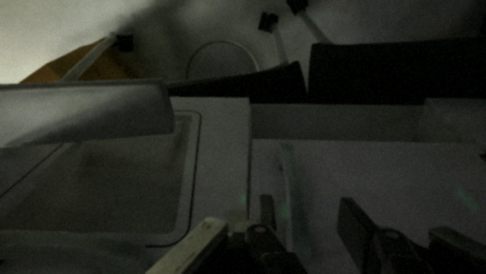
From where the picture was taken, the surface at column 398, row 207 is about 23.6 centimetres away.
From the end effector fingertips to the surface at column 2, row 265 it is 20.1 centimetres.
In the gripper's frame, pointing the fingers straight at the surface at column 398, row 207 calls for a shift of 9.0 centimetres to the right and 3.1 centimetres down.
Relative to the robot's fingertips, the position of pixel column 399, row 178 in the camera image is higher.
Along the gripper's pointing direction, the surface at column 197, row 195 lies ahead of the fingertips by 7.9 centimetres.
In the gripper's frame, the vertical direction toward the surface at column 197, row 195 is down.
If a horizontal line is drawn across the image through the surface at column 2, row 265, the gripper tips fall above it.
